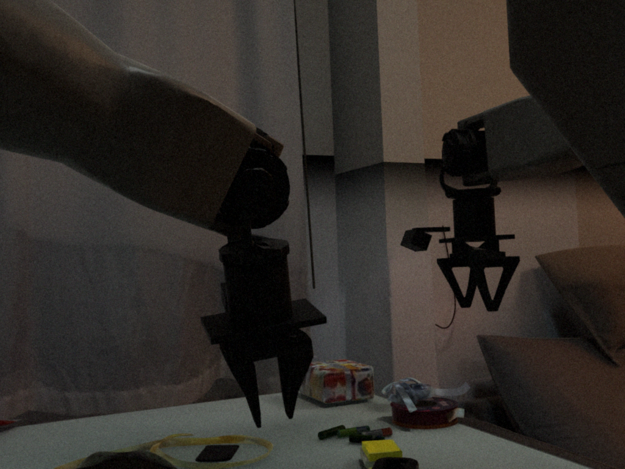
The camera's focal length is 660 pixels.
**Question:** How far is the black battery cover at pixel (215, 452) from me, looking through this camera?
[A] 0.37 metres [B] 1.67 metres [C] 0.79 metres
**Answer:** C

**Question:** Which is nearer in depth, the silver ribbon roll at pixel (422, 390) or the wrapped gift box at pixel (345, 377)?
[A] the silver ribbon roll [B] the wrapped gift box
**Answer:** A

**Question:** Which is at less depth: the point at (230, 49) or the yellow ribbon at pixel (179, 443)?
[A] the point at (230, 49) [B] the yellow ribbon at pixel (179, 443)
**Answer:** B

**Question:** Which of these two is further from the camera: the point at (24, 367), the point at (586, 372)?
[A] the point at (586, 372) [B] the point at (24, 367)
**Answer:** A

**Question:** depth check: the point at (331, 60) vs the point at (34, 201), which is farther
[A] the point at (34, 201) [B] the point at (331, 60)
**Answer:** B

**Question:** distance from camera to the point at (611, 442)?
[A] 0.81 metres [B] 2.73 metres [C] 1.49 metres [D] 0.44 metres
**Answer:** C

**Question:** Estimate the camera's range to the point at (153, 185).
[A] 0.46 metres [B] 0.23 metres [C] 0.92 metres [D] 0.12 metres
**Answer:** A

